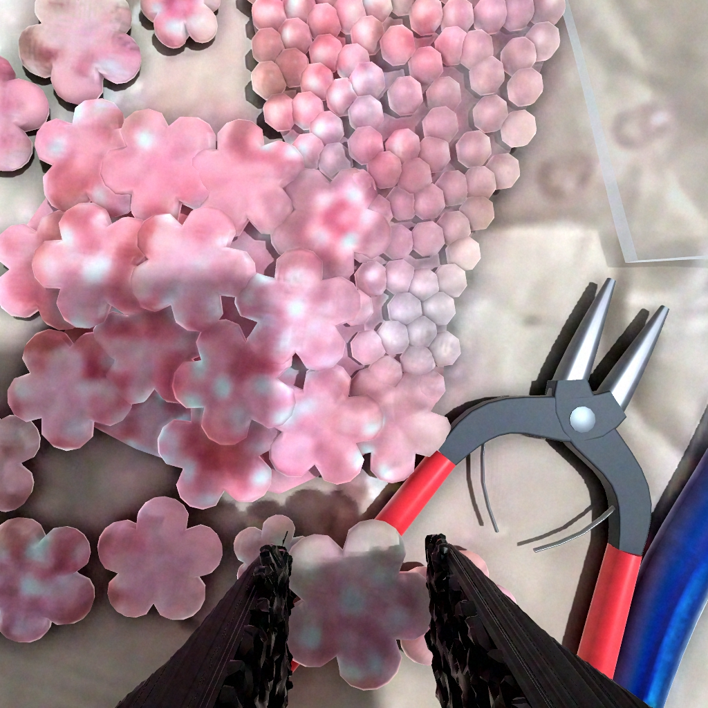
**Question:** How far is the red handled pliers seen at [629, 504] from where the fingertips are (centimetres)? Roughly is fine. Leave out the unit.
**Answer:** 7

